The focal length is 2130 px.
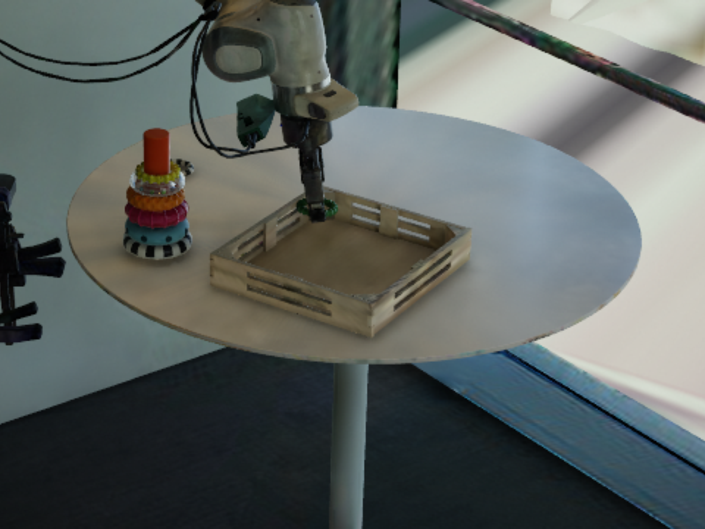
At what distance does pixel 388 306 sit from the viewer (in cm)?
308.4

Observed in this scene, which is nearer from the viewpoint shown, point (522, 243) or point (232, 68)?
point (232, 68)

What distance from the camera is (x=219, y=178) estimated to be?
3.526 m

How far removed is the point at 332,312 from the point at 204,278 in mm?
237

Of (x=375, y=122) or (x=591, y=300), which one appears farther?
(x=375, y=122)

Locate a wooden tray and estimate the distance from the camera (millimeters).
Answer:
(363,300), 3048 millimeters

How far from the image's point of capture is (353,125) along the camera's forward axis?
147.30 inches

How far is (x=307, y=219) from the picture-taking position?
338.2cm

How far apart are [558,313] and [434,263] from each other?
0.672ft

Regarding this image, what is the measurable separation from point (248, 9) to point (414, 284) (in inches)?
18.56

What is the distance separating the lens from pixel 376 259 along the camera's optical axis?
10.740 ft

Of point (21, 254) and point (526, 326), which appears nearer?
point (526, 326)

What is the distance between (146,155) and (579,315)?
69.2 cm

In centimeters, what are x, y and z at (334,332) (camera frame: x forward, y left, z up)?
(307.1, 2.7, -9.9)

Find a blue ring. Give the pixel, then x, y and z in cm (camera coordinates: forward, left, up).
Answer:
[154,234], at (322.7, 29.9, 4.6)

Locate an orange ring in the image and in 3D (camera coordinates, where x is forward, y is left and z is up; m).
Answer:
(147,202), at (3.209, 0.309, 0.094)

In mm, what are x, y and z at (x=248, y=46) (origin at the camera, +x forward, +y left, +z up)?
(3094, 151, 317)

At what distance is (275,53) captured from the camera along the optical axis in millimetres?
3108

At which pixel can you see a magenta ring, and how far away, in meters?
(176, 216), 3.230 meters

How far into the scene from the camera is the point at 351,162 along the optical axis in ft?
11.819

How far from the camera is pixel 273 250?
3.288m
